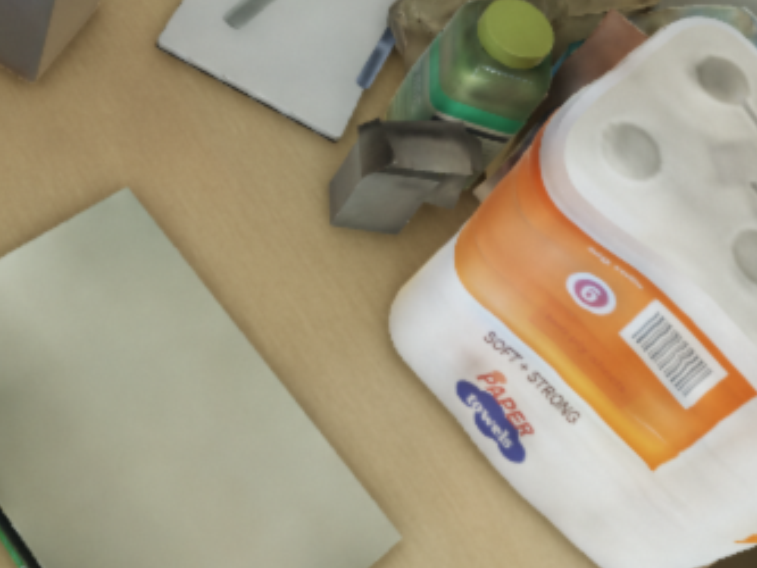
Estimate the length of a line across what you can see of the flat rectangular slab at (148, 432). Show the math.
Actual size: about 22.8 cm
Edges: (9, 542), (254, 350)
Size in pixels = sqrt((254 - 9)^2 + (542 - 350)^2) = 311 px
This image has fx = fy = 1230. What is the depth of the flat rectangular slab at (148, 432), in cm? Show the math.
Depth = focal length * actual size / size in pixels = 1230 * 22.8 / 311 = 90.2 cm
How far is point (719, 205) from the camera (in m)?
0.817
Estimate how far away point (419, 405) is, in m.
1.000
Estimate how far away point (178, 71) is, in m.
1.110
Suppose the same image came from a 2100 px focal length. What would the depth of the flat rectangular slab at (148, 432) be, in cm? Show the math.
Depth = focal length * actual size / size in pixels = 2100 * 22.8 / 311 = 154.0 cm
